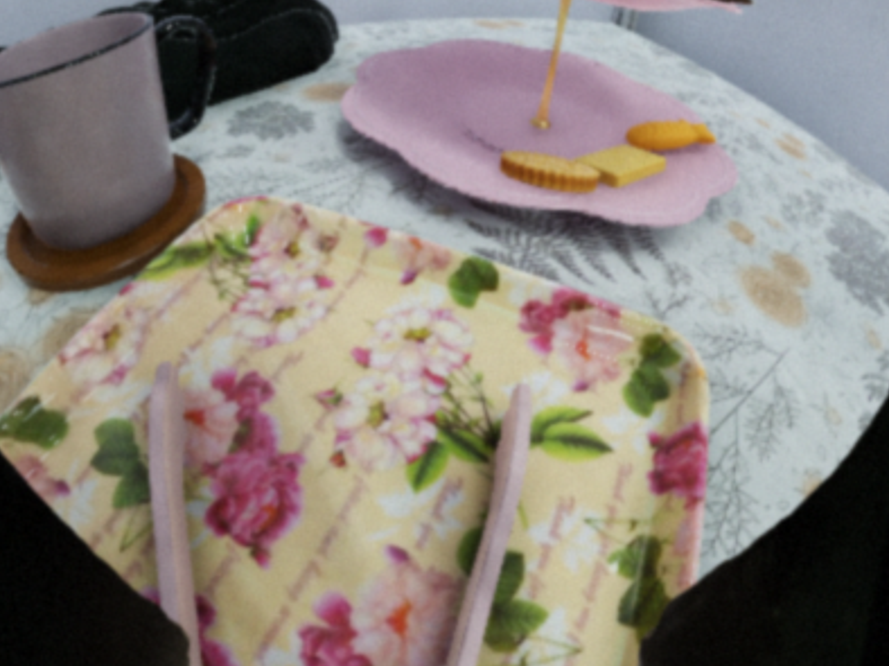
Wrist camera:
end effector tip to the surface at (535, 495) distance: 8.0 centimeters.
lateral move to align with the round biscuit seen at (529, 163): 6.1 centimeters to the right.
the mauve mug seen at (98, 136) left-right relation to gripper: Left.
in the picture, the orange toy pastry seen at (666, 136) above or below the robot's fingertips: Above.
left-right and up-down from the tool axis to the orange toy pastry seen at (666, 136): 16.8 centimeters to the right, then 19.5 centimeters up.
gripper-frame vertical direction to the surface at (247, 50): Up.
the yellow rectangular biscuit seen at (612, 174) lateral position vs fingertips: 11.2 centimeters to the right.
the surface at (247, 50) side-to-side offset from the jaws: 11.1 centimeters to the left.
